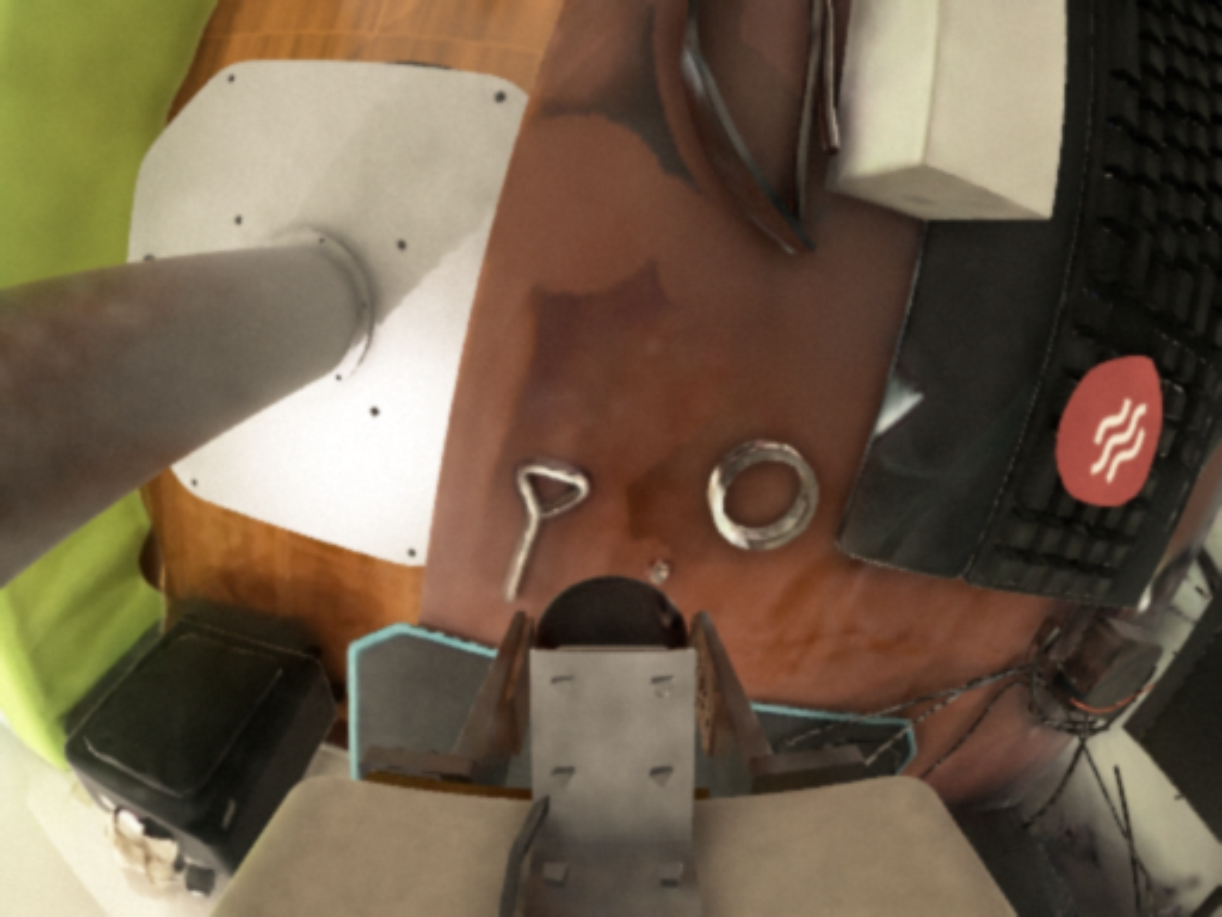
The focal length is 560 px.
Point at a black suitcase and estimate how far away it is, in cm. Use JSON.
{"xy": [194, 746], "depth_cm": 72.8}
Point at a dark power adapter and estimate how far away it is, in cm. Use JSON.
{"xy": [1108, 648], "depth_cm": 24.1}
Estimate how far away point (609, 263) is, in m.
0.195
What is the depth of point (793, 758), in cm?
10.7
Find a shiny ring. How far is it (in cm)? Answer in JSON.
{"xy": [788, 533], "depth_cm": 22.1}
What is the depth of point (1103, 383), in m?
0.170
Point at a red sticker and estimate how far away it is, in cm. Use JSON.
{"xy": [1118, 435], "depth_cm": 17.7}
